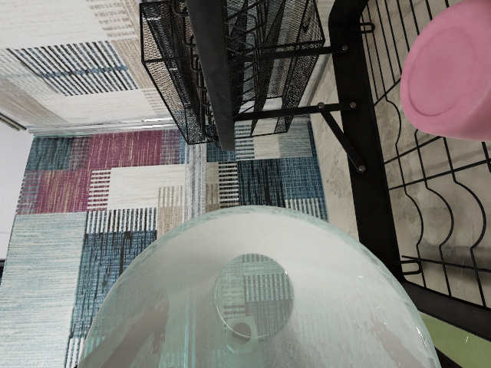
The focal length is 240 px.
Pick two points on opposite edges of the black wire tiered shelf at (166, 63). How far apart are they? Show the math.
Actual size ≈ 33.5 cm
Opposite edges: (150, 2), (189, 144)
Apparent size = √((189 − 150)² + (144 − 2)²) = 147 px
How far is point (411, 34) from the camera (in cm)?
30.1
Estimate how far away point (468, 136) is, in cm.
11.6
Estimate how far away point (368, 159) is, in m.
0.337
